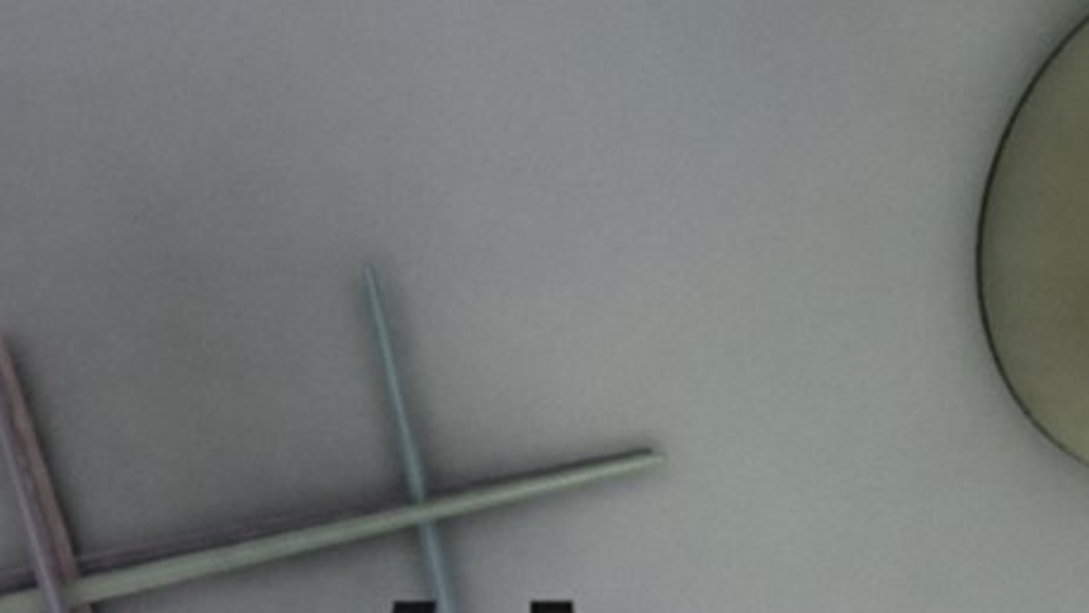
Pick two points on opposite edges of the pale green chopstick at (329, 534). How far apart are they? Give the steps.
True size ≈ 17.1 cm
Edge pixels: (64, 595), (667, 458)
Size in the image = √((667 − 64)² + (595 − 458)²) = 618 px
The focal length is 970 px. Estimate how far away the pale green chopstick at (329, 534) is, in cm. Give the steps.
Depth = focal length × true size / size in the image = 970 × 17.1 / 618 = 26.8 cm
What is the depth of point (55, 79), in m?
0.25
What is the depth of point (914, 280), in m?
0.29
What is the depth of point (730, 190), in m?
0.28
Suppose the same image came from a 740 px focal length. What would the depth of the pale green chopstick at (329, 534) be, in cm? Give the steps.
Depth = focal length × true size / size in the image = 740 × 17.1 / 618 = 20.5 cm
